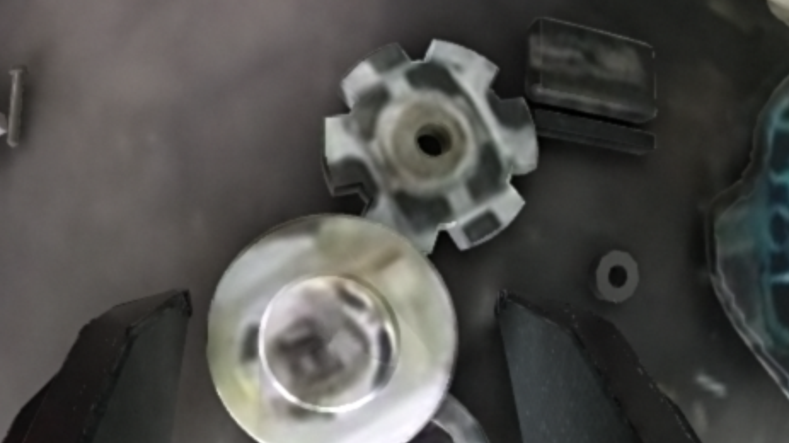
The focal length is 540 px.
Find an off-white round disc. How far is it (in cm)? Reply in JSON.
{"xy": [365, 348], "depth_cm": 9.3}
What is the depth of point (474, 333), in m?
0.106
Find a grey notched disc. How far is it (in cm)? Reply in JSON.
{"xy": [382, 159], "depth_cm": 9.8}
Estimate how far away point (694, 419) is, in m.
0.107
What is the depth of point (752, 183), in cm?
9.3
